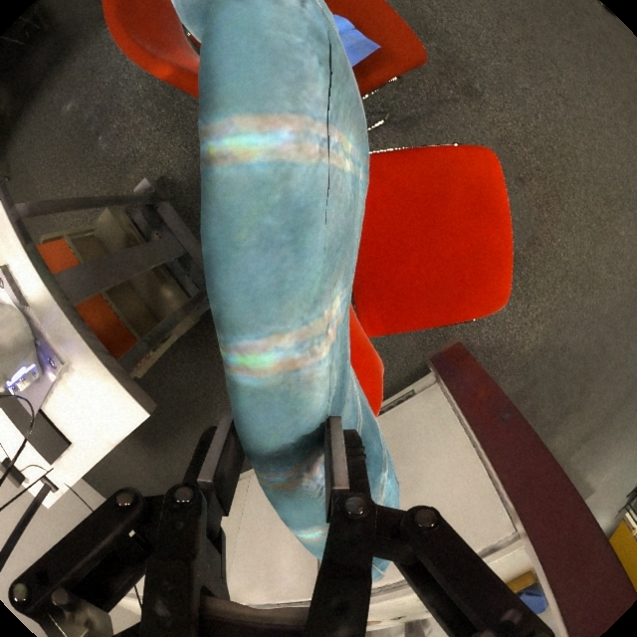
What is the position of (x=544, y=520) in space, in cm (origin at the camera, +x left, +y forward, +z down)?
(-52.4, 41.7, 46.6)

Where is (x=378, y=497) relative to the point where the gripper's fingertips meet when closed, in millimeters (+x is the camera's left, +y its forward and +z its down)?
(-60, 78, 90)

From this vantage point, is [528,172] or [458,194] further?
[528,172]

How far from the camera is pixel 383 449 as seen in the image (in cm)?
23.8

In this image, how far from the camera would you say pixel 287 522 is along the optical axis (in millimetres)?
119

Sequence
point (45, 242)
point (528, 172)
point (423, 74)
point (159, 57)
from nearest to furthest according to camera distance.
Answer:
point (159, 57) → point (45, 242) → point (423, 74) → point (528, 172)

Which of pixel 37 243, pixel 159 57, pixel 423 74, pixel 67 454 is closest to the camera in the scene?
pixel 159 57

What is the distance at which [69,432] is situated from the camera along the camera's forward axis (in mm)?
470

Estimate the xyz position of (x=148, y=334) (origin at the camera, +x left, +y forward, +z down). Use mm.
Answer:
(363, 554, 35)

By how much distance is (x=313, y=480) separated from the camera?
10.9cm

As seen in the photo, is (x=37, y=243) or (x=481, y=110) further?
(x=37, y=243)

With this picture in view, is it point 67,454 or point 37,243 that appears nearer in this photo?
point 67,454

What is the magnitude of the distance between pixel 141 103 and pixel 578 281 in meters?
2.204

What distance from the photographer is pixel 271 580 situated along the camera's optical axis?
2.397 feet

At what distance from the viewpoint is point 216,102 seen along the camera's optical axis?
0.171ft

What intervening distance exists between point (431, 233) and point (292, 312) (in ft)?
2.067

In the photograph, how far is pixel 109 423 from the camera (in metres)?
0.445

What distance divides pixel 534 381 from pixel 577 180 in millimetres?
1092

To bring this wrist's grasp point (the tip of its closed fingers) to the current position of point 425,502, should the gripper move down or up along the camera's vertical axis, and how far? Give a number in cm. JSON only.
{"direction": "down", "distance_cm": 50.1}

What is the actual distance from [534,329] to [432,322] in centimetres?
93.6

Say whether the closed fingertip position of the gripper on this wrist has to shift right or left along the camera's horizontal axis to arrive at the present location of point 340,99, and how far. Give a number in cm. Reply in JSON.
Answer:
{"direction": "right", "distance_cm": 2.1}

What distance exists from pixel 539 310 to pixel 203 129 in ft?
5.101

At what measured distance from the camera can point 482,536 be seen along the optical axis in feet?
1.675

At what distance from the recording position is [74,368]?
400mm

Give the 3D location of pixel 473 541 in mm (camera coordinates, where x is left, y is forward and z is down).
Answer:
(-391, 515, 565)

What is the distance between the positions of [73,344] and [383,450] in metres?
0.509

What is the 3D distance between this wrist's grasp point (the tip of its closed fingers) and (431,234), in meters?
0.622
